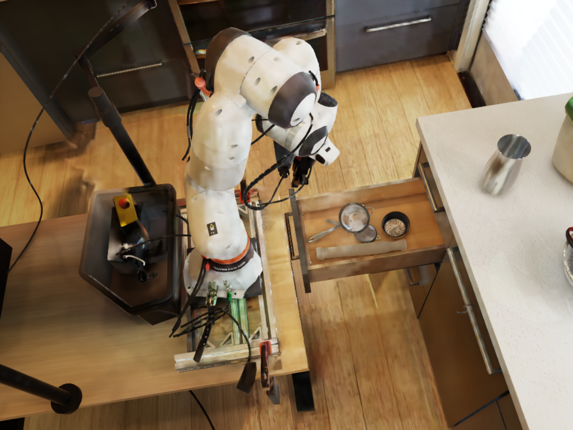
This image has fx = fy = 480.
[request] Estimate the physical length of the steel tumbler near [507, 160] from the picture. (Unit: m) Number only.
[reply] 0.17
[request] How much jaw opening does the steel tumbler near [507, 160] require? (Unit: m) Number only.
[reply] 0.08
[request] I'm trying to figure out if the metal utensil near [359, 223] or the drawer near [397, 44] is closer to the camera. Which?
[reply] metal utensil
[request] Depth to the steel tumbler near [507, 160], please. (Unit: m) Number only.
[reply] 1.14
